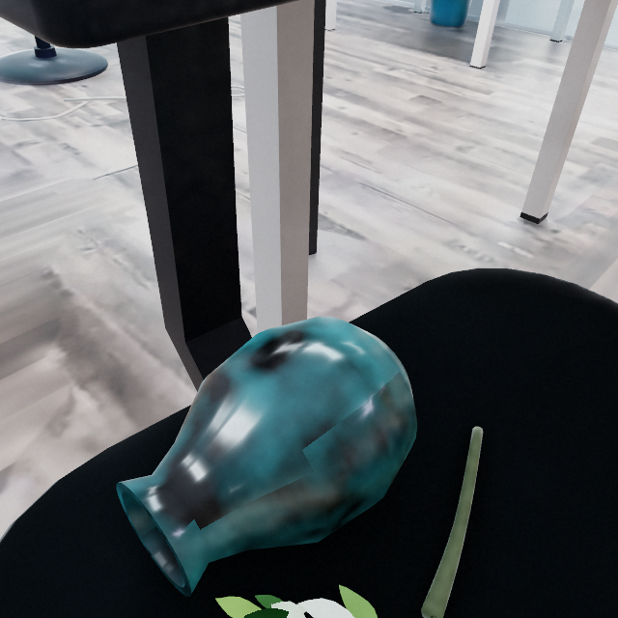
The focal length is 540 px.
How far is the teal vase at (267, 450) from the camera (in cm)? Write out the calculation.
Actual size: about 13.1 cm
Edge pixels: (139, 536), (401, 362)
Size in the image = sqrt((401 - 139)^2 + (536 - 362)^2) = 315 px
Distance = focal length * actual size / size in the image = 540 * 13.1 / 315 = 22.5 cm
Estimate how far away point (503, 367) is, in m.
0.352
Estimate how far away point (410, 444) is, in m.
0.242
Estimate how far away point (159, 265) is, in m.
0.404
